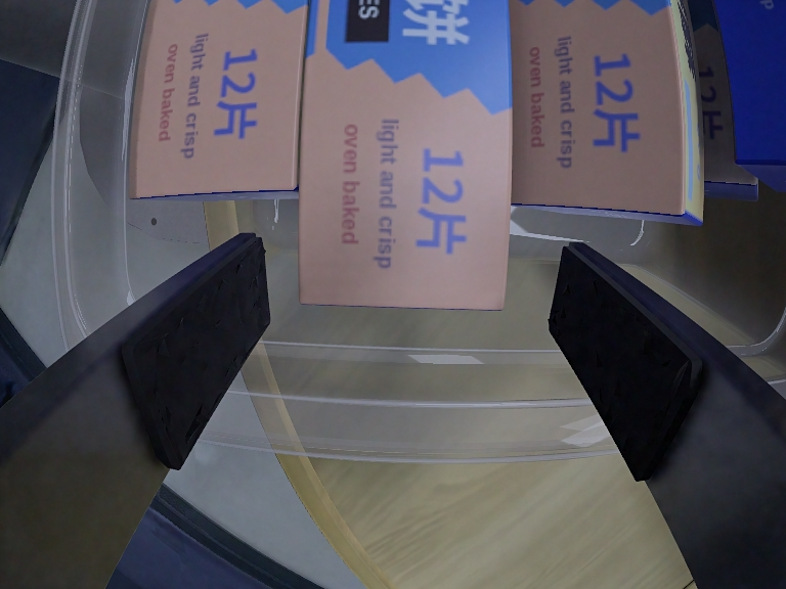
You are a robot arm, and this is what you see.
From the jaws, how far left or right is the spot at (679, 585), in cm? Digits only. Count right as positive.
28.7
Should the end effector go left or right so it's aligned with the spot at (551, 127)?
right
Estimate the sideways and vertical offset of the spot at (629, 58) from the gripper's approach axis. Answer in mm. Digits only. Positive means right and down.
[54, -58]
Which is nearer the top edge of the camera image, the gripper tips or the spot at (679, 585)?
the gripper tips
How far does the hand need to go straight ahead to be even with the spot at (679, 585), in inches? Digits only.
1.7
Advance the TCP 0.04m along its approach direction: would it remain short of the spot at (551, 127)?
no
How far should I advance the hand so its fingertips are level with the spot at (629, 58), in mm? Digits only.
8
